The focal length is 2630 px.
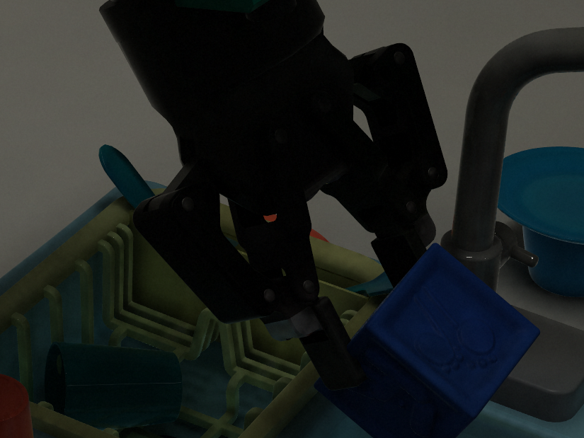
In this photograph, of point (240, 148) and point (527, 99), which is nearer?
point (240, 148)

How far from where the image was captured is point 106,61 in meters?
1.510

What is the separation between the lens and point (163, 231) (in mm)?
965

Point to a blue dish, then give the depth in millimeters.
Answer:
(580, 201), 1332 millimeters

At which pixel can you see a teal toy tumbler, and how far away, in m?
[139,395], 1.125 m

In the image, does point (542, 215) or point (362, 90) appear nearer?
point (362, 90)

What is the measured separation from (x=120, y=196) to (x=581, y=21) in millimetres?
472

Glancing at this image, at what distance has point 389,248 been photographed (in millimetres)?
1032

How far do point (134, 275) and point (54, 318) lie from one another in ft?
0.229

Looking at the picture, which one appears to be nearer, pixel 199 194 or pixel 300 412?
pixel 199 194

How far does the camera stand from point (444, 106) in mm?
1493

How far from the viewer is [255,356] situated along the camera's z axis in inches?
46.07

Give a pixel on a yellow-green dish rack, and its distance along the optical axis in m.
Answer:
(165, 318), 1.187 m

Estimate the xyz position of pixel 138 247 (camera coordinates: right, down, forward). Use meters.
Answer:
(-0.070, 0.013, 1.188)

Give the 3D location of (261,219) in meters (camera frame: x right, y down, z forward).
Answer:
(-0.012, 0.000, 1.010)

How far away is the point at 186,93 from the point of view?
0.970 metres

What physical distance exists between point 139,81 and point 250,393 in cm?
23.8

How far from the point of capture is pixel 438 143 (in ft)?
3.399

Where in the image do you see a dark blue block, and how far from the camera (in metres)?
(408, 393), 0.993 metres

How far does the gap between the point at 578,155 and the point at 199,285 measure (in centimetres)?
43.1

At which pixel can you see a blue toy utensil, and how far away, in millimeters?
(111, 156), 1185 millimeters

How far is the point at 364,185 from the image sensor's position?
101.6 centimetres
